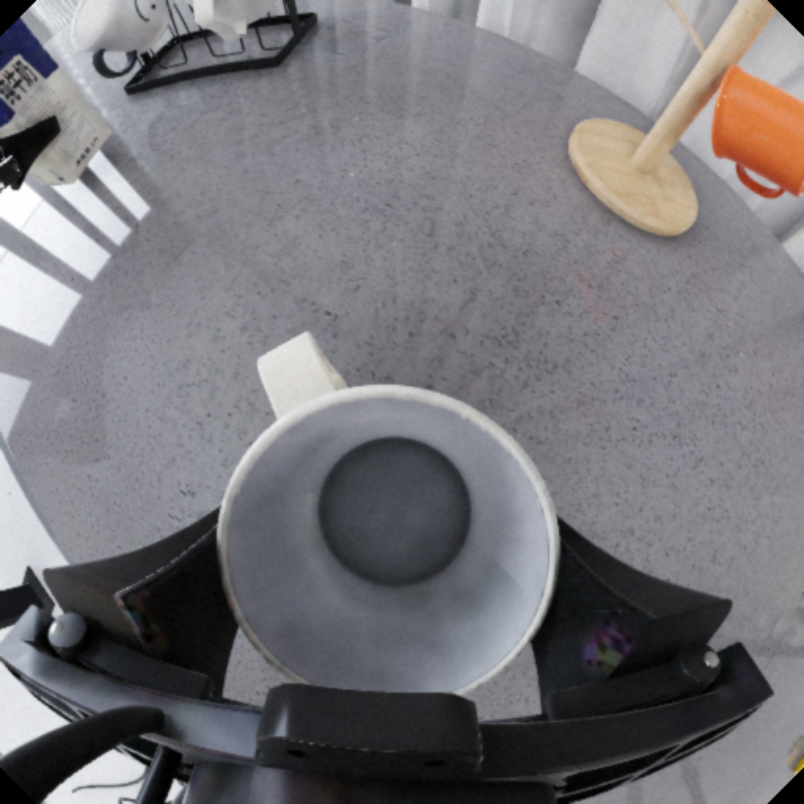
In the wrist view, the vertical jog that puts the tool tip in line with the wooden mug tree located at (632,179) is 16.8 cm up.
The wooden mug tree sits 22.4 cm from the camera.
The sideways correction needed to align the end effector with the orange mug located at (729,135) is 20.2 cm right.
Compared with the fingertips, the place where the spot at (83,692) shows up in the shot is lower.
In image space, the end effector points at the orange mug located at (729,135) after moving up.
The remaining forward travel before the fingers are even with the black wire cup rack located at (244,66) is 25.7 cm.
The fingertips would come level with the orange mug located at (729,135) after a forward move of 7.4 cm.
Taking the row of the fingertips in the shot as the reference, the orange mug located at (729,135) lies above it.
